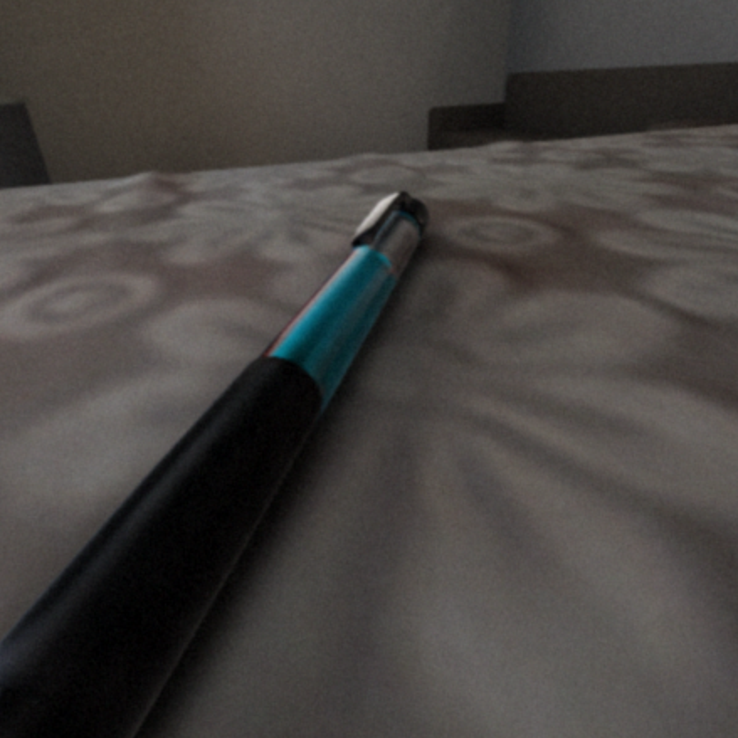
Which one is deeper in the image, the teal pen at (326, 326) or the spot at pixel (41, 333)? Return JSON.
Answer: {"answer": "spot at pixel (41, 333)"}
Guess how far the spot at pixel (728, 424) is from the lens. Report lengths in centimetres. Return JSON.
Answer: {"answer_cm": 5.6}
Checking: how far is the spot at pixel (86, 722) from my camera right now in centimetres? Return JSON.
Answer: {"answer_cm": 2.7}
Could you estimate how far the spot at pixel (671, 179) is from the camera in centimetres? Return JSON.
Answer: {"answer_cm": 16.9}
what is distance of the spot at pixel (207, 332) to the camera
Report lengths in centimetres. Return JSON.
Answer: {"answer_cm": 7.9}
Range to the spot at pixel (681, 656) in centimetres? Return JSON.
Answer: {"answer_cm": 3.6}
